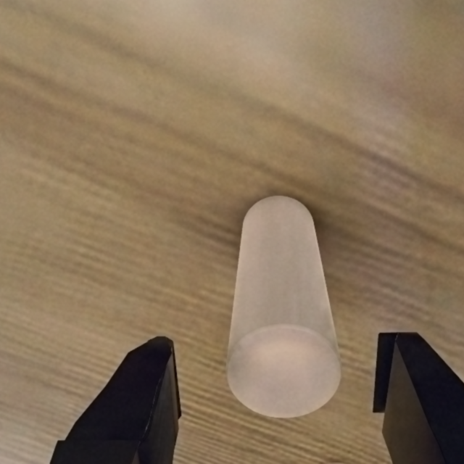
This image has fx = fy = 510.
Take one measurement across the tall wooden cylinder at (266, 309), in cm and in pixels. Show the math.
Actual size ≈ 2.8 cm
Edges: (232, 316), (328, 297)
Size in the image = √((328 − 232)² + (316 − 297)²) = 98 px
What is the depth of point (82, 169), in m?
0.200
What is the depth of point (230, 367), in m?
0.126
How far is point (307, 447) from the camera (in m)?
0.259
